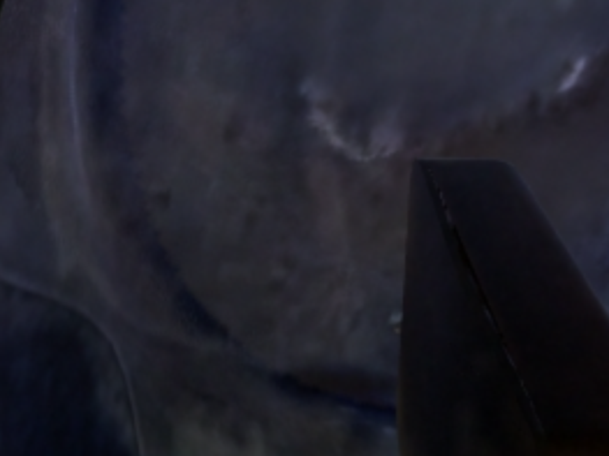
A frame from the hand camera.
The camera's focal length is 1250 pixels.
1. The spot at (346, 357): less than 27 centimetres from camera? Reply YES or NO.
YES
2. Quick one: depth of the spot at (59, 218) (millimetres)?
109 millimetres or so.
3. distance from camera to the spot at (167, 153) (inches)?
That's 5.3 inches.
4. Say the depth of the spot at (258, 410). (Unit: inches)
5.9 inches from the camera.
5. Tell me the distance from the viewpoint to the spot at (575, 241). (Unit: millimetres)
The camera is 177 millimetres from the spot at (575, 241).
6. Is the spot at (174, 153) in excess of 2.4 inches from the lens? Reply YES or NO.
YES
